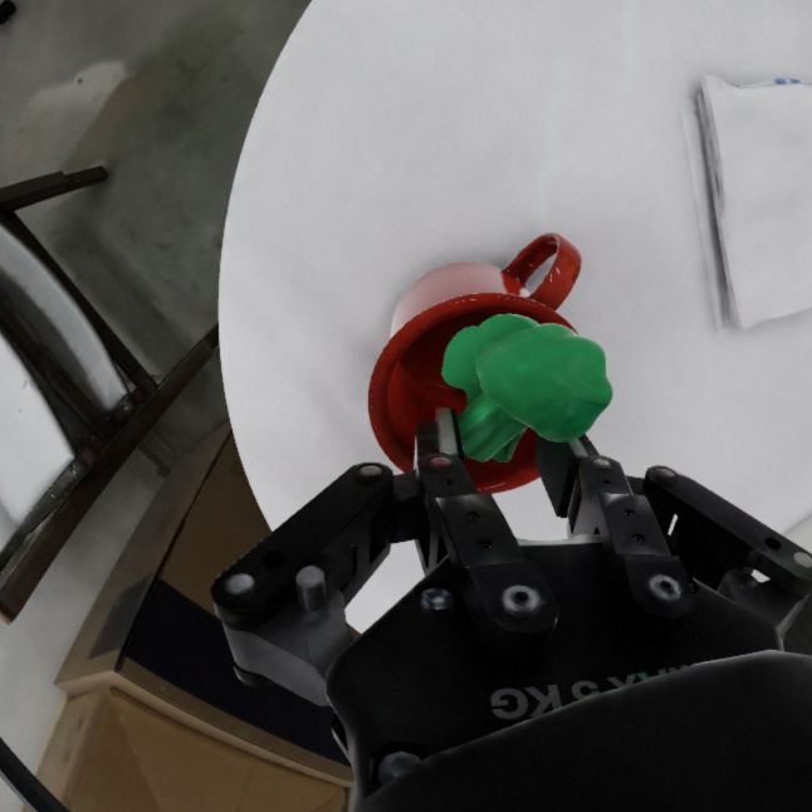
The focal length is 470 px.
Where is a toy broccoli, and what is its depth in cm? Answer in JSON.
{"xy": [554, 375], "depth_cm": 12.5}
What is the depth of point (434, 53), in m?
0.184
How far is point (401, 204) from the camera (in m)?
0.220
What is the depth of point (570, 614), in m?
0.072
